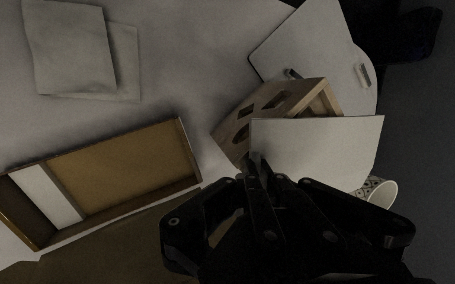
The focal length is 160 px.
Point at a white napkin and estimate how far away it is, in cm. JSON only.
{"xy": [76, 35], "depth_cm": 20.0}
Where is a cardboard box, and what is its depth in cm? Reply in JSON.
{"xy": [99, 188], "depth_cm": 27.4}
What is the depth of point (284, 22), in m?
0.279
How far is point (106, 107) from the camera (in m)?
0.246
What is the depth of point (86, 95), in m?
0.233
